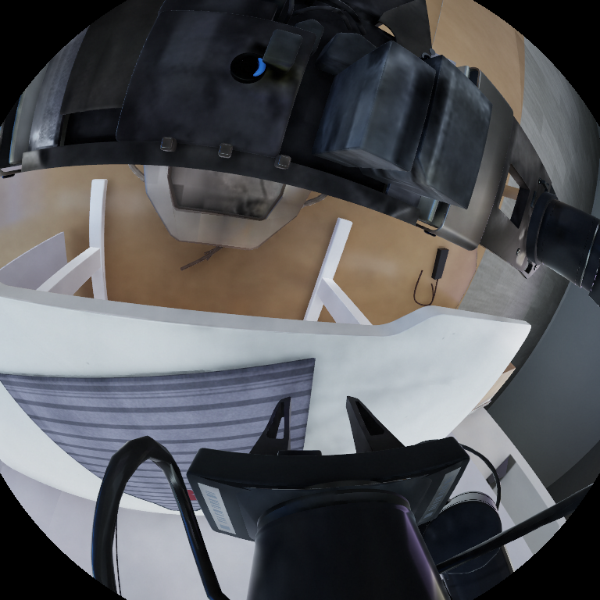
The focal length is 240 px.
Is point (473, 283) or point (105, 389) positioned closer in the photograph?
point (105, 389)

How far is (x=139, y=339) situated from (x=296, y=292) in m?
0.91

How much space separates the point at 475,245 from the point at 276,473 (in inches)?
7.63

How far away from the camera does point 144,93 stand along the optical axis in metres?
0.06

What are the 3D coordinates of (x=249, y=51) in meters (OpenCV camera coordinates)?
(-0.024, -0.118, 0.067)

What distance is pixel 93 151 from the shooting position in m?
0.07

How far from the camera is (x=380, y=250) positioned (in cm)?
103.3

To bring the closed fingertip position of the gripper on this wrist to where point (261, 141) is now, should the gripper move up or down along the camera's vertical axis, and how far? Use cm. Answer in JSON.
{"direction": "up", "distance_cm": 14.6}

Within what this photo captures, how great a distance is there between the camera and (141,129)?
2.92 inches

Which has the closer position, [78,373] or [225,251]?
[78,373]

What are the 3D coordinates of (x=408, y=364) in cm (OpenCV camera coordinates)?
(10.3, 6.1, 20.5)

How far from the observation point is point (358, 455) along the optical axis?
74mm

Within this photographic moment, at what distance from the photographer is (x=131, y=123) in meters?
0.07

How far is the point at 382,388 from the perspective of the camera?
0.697ft

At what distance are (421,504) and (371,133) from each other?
14.7 centimetres

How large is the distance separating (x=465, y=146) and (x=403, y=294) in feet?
4.04

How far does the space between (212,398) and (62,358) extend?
4.69 inches

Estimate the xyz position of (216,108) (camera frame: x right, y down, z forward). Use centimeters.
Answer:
(-3.9, -8.9, 8.0)

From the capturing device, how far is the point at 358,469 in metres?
0.07

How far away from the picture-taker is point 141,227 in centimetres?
70.5

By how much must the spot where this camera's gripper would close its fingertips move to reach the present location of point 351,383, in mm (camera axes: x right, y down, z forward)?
(31, 1, 36)

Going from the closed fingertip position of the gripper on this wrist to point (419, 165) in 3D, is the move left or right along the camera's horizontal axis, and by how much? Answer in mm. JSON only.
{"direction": "right", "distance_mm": 39}

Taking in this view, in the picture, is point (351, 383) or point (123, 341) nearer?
point (123, 341)

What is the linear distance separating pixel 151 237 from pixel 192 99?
83.6 centimetres

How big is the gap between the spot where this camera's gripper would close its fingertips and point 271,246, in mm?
794

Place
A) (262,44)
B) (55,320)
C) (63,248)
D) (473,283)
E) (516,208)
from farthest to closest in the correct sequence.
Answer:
(473,283) > (63,248) > (516,208) > (55,320) > (262,44)

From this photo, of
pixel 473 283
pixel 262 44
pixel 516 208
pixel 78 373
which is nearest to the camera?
pixel 262 44
